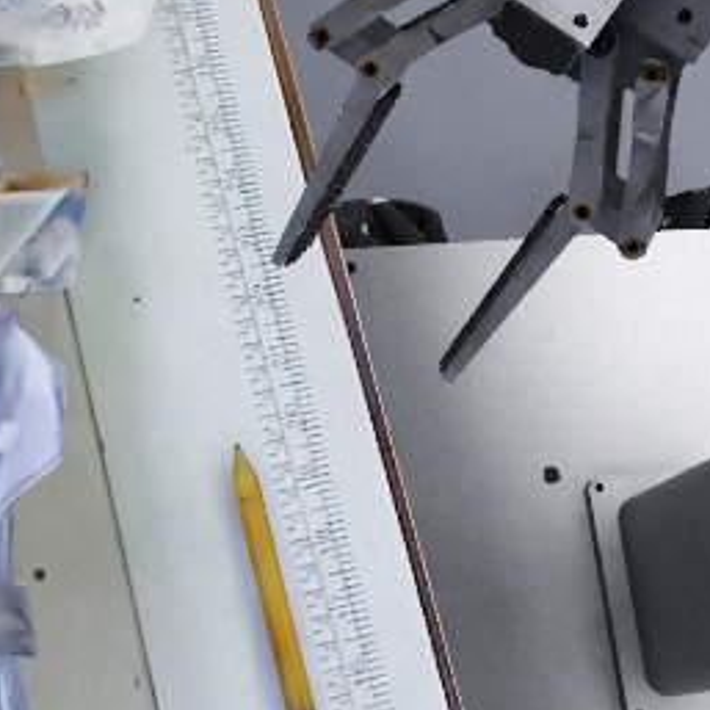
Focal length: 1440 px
- Work out how far the folded paper notes at (6, 459) is from the camera's viewpoint.
- The folded paper notes at (6, 459) sits about 32.8 centimetres away.
- Work out how far the spot at pixel (484, 75) is from the camera's viewpoint.
- The spot at pixel (484, 75) sits about 148.9 centimetres away.
- Work out how far the orange pencil at (302, 705) is from the camera's viewpoint.
- The orange pencil at (302, 705) sits about 52.9 centimetres away.
- Work out how far the spot at pixel (78, 219) is from the camera's viewpoint.
- The spot at pixel (78, 219) sits about 57.3 centimetres away.
- Work out how far the spot at pixel (553, 446) is from the camera's viewpoint.
- The spot at pixel (553, 446) sits about 104.9 centimetres away.
